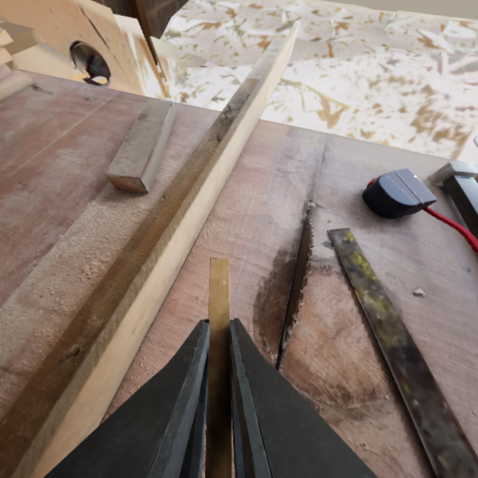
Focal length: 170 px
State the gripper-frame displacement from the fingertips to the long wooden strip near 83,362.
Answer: 10.0 cm left, 4.8 cm down and 1.6 cm forward
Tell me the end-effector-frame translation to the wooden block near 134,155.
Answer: 14.5 cm left, 12.1 cm up and 24.2 cm forward
